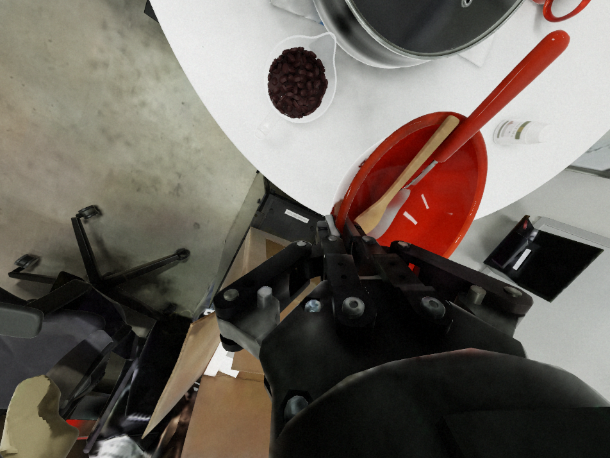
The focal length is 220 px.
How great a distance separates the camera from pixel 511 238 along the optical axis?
2.401 feet

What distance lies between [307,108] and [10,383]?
4.225 feet

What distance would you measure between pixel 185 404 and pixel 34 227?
1.01 m

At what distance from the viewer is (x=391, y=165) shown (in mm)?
210

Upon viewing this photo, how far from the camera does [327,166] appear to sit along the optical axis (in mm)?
378

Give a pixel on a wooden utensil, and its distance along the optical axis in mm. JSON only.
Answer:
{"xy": [432, 144], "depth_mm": 156}

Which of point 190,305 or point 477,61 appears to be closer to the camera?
point 477,61

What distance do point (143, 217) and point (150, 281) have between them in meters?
0.37

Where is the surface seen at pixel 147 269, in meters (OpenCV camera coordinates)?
(-0.745, 0.190, 1.024)

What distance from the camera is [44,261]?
1016 mm

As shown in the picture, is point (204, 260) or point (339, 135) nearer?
point (339, 135)

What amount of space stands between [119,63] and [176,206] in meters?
0.55

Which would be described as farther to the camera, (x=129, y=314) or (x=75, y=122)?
(x=129, y=314)

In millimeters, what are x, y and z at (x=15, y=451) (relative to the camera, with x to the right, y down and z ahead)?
(-483, 371, 361)

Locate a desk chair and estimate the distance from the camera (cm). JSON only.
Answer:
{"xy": [41, 350], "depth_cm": 71.6}

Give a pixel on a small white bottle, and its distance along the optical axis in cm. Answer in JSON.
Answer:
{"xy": [539, 131], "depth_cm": 35.0}

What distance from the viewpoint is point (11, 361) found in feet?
2.33

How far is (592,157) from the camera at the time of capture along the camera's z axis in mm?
757

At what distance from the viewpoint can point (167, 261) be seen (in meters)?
1.04

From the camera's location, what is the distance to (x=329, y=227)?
0.14 meters
